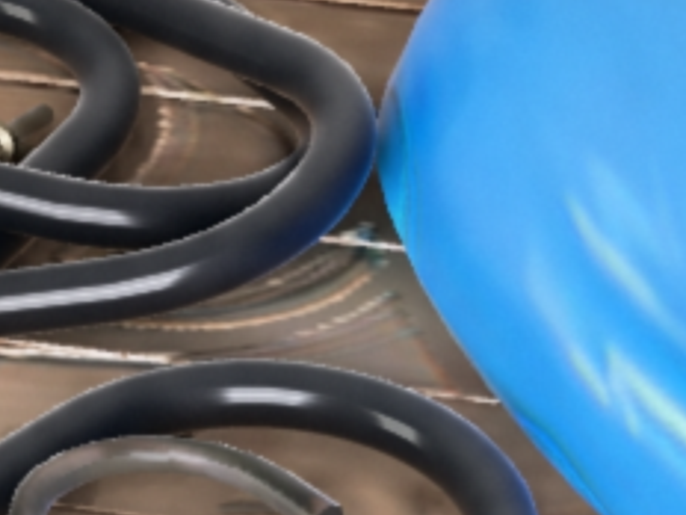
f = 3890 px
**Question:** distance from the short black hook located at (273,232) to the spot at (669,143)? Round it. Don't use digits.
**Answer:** three inches

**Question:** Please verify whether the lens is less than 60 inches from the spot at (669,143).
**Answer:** yes

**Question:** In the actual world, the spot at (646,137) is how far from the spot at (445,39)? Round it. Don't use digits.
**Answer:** three inches

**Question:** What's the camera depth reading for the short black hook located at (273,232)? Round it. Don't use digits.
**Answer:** twenty-nine inches

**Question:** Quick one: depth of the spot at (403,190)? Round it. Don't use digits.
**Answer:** thirty inches

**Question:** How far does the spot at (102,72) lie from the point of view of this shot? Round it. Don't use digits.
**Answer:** thirty-two inches

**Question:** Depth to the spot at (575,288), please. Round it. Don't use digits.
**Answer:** twenty-eight inches

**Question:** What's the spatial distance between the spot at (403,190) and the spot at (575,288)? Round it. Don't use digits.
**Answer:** three inches

